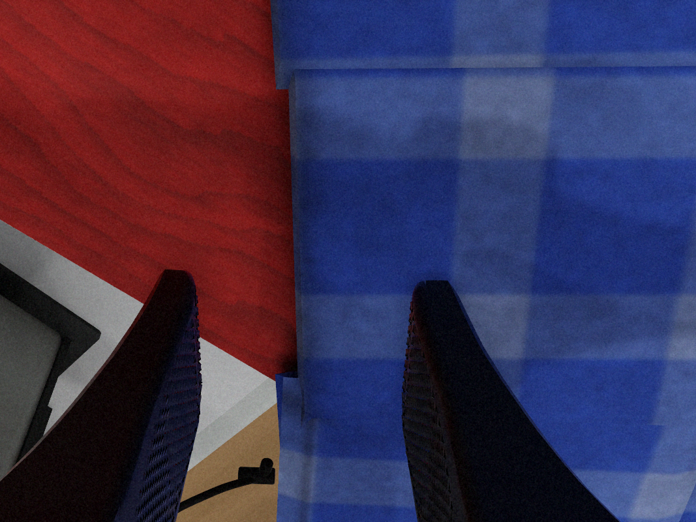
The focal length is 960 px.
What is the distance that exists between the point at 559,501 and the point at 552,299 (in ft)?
0.243

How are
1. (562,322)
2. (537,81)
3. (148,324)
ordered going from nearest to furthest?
(148,324), (537,81), (562,322)

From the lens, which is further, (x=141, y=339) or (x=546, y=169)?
(x=546, y=169)

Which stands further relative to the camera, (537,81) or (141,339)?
(537,81)

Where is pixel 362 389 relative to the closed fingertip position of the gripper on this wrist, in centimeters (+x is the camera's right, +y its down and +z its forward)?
(1.0, 1.3, 3.2)

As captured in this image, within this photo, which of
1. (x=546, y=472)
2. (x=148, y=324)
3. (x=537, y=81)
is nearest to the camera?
(x=546, y=472)

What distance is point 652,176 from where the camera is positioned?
0.160 m

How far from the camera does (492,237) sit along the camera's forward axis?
6.50 inches

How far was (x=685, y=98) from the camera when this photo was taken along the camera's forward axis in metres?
0.153

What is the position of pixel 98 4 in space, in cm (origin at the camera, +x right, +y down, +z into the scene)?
(-3.9, -4.0, 14.8)

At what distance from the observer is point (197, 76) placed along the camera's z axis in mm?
155

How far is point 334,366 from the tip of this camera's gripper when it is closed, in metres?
0.031

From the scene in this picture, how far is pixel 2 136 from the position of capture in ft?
0.529

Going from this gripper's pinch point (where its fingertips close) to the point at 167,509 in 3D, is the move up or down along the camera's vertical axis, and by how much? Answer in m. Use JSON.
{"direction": "down", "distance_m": 0.023}

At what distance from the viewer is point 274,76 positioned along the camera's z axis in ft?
0.509

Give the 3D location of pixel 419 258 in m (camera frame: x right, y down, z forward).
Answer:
(0.012, -0.001, 0.167)

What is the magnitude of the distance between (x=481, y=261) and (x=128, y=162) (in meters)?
0.063

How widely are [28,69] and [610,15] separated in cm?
9.2

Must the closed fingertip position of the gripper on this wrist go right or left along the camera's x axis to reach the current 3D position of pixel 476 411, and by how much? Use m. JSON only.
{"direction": "right", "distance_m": 0.023}

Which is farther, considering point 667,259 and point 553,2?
point 667,259

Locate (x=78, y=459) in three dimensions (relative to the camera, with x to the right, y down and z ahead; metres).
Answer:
(-0.030, 0.022, 0.105)

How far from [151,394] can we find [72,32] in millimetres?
66

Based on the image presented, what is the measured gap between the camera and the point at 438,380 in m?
0.120

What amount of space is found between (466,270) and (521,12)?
1.81 inches

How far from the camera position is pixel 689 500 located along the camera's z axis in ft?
0.672

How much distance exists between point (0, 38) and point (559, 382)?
115 millimetres

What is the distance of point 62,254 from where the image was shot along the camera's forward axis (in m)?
0.175
